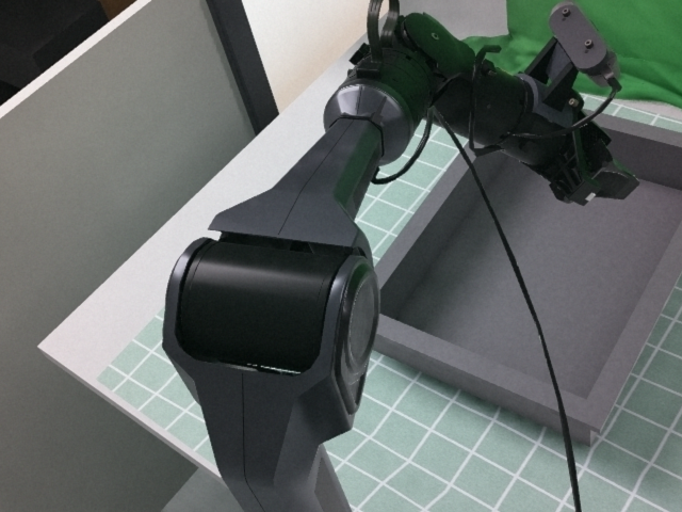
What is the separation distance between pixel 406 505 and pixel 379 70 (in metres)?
0.441

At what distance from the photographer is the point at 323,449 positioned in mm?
478

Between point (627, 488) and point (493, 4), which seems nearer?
point (627, 488)

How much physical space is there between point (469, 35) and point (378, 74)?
0.752m

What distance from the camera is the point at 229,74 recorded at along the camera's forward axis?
54.42 inches

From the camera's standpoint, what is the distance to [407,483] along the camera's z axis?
820 mm

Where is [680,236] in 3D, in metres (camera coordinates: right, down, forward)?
(0.336, -0.020, 0.855)

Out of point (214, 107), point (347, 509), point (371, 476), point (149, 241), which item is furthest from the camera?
point (214, 107)

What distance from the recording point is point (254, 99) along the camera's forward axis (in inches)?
55.36

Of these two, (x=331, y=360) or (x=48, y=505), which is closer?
(x=331, y=360)

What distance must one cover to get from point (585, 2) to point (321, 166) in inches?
28.53

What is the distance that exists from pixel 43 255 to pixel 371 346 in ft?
2.965

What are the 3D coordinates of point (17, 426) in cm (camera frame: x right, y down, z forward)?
(-49.0, 25.7, 131.8)

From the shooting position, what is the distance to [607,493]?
774mm

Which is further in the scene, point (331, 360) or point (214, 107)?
point (214, 107)

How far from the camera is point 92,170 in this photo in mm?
1242

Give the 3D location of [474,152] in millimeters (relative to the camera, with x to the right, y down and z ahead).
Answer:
(97, -75, 625)

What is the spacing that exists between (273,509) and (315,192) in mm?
168

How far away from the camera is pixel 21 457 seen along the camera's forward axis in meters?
1.349

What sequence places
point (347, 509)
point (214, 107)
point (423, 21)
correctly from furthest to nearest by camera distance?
point (214, 107)
point (423, 21)
point (347, 509)

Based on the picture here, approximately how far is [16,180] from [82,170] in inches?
4.06

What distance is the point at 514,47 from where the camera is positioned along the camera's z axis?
1.177 meters

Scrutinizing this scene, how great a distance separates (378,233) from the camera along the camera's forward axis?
3.386 feet
